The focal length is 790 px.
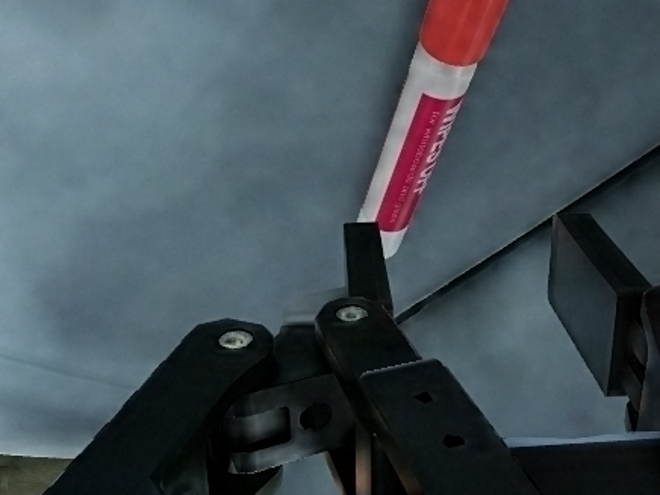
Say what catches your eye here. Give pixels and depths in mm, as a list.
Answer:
- marker [397,186]: 244 mm

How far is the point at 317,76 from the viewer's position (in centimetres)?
22.4

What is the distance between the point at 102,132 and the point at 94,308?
0.095m

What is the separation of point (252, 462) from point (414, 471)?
43mm

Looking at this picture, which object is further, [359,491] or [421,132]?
[421,132]

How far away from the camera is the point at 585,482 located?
94mm

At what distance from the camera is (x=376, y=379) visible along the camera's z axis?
10.2 cm

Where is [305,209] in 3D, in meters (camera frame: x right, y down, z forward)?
(-0.009, -0.013, 0.271)

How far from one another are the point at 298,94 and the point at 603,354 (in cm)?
12.2

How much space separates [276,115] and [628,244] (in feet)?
0.423

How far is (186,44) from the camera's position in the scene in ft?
0.702

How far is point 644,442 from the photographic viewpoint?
101 mm

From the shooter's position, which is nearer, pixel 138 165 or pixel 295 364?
pixel 295 364

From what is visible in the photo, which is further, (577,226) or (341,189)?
(341,189)

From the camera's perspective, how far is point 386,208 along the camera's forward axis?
25.3 cm

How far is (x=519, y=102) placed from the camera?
235 millimetres

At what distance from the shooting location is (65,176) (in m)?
0.255

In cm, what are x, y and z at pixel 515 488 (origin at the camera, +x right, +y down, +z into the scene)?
(1.9, 2.5, 8.3)
